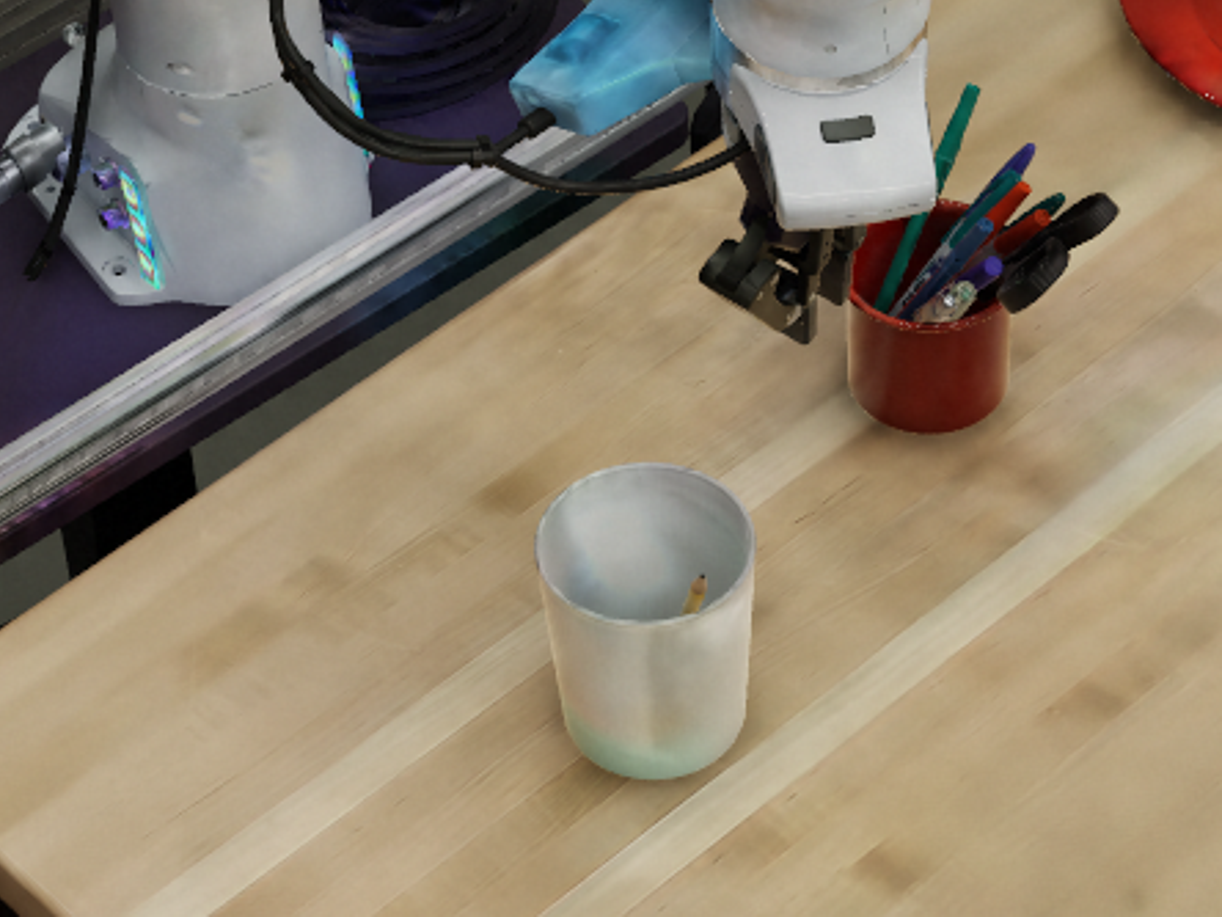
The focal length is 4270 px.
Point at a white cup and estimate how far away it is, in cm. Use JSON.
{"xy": [612, 634], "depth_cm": 186.8}
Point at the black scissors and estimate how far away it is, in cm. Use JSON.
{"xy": [1033, 257], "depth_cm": 198.4}
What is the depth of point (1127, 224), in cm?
217.9
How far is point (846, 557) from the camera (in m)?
2.033
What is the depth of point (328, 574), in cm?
205.6
